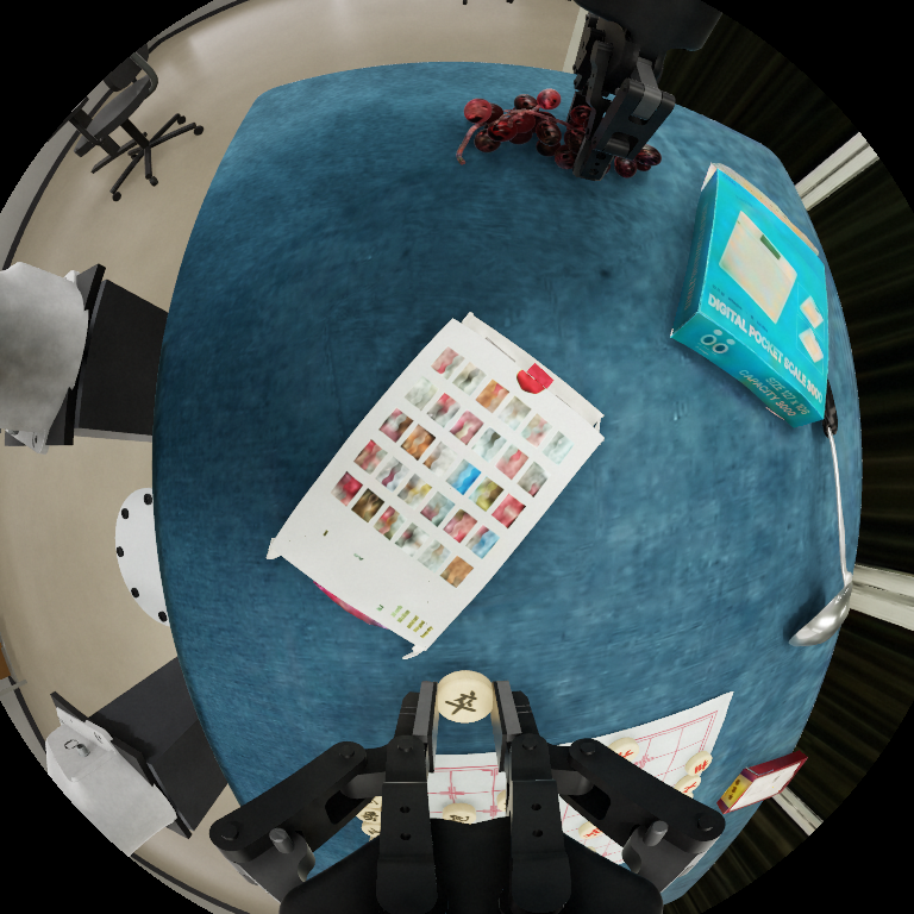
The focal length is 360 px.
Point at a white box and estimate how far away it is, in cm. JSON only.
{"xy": [394, 482], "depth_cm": 16.3}
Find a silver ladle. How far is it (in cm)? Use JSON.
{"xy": [813, 637], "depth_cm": 15.2}
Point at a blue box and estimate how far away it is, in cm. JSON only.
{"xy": [762, 280], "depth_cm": 15.4}
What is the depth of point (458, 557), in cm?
16.3
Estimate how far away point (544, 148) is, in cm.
17.5
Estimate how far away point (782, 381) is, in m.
0.156
